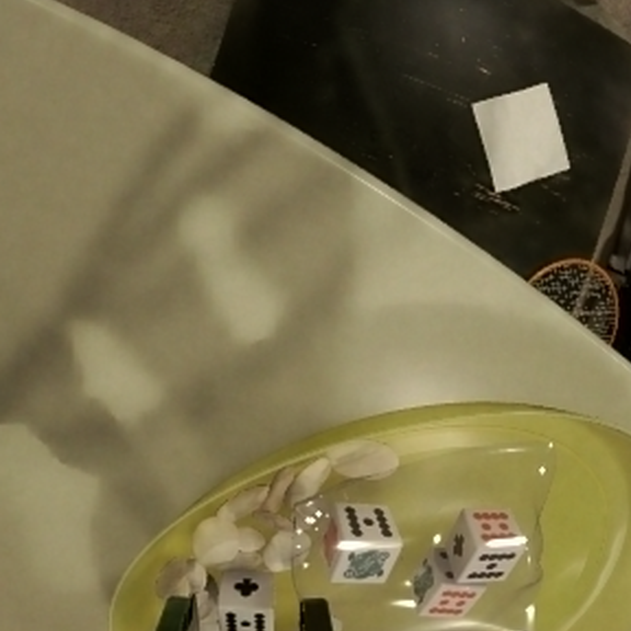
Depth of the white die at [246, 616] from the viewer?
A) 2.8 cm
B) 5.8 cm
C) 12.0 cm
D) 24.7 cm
C)
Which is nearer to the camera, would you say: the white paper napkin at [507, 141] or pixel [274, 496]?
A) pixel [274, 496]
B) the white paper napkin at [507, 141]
A)
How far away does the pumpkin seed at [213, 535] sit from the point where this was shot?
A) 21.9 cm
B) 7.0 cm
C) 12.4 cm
C)
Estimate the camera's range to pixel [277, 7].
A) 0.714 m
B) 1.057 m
A)
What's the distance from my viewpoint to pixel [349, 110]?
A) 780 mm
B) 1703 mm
A)
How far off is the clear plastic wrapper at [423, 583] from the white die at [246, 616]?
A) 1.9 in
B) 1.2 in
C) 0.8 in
A)
